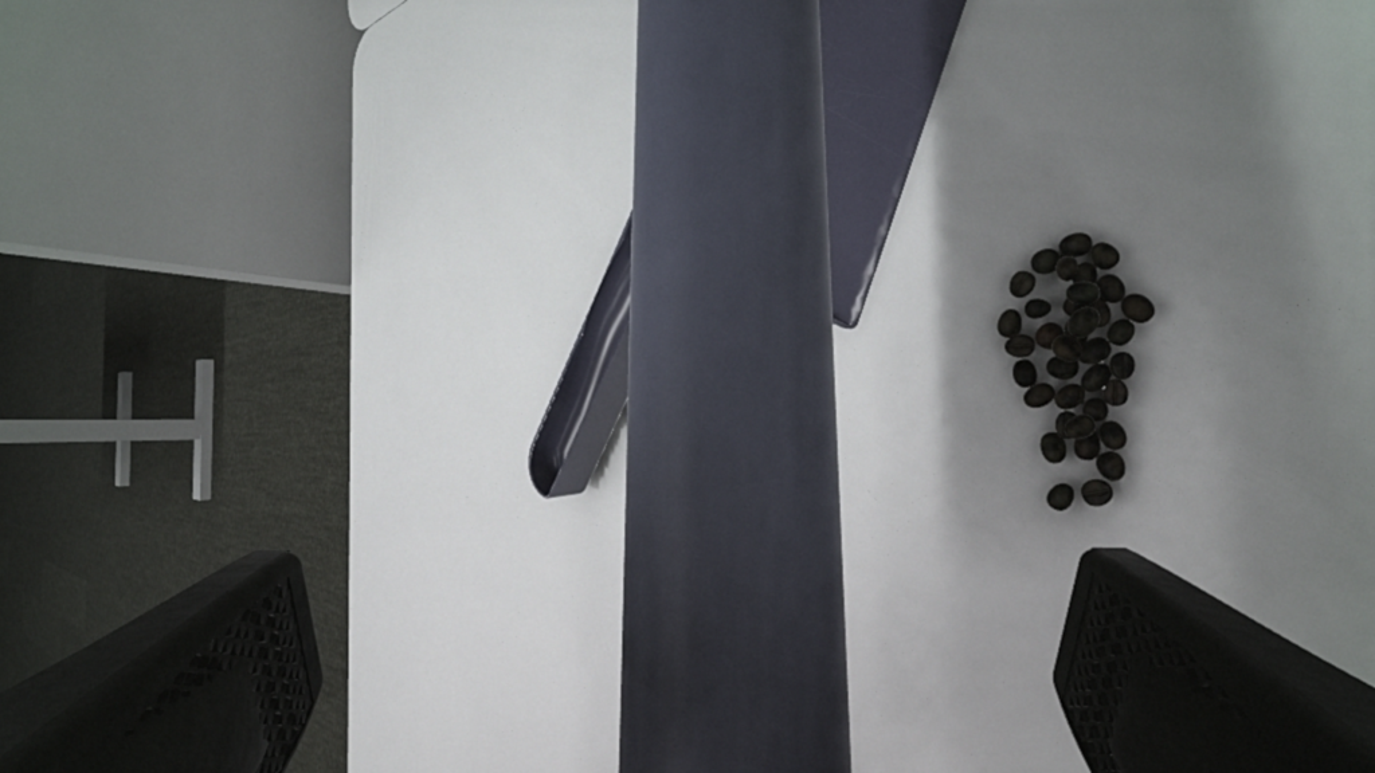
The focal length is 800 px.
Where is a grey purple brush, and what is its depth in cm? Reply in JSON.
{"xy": [729, 89], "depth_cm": 9.9}
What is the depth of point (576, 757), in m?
0.415
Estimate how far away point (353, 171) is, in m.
0.599
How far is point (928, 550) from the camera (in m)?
0.292
